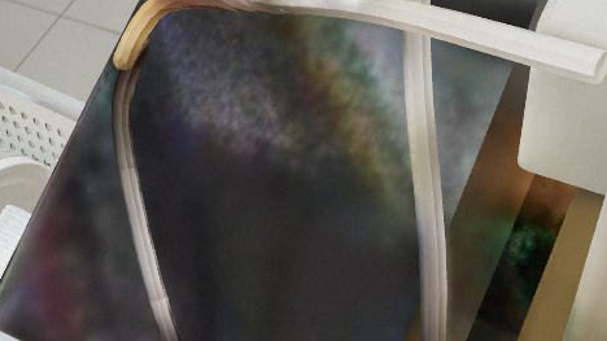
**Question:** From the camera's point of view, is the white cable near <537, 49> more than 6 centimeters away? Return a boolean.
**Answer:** True

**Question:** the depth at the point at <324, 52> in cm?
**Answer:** 29

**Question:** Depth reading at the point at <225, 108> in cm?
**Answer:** 29

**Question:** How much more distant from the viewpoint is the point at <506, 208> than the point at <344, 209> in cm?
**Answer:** 7

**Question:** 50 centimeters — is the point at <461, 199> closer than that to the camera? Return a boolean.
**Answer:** True

